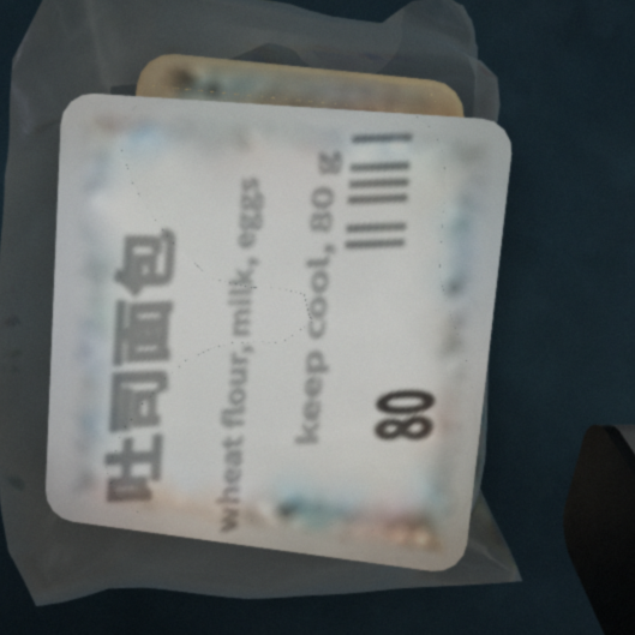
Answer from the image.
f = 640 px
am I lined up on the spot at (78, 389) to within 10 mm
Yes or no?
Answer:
No
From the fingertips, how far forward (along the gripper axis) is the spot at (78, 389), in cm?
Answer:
1.2 cm forward.
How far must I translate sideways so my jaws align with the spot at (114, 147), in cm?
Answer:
About 2.3 cm left.
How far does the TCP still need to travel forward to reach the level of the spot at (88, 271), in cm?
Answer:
2.0 cm.
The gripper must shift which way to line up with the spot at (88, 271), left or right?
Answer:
Left!
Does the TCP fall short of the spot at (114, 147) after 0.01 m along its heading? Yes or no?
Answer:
Yes
